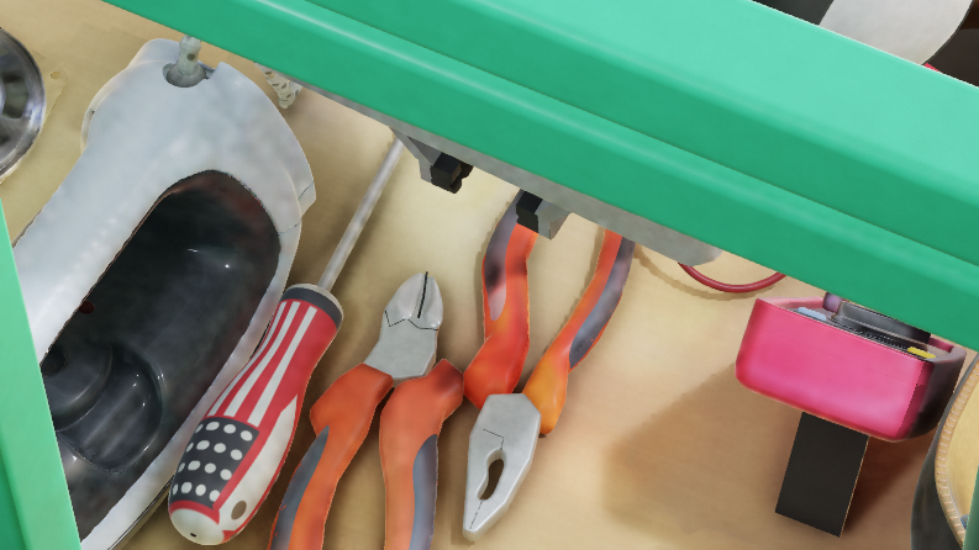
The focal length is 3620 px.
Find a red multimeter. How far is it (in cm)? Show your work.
Pixel: (904, 384)
Edge pixels: (734, 375), (899, 441)
Size in pixels = sqrt((899 - 734)^2 + (441 - 375)^2) = 178 px
Actual size ≈ 6.4 cm
Depth = focal length * actual size / size in pixels = 3620 * 6.4 / 178 = 130.2 cm
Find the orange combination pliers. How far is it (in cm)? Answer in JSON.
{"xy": [500, 370], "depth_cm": 141.9}
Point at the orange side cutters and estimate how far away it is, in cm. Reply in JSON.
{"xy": [414, 484], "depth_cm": 138.9}
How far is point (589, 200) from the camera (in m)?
1.296
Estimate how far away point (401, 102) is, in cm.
57.1
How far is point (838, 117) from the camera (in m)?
0.528
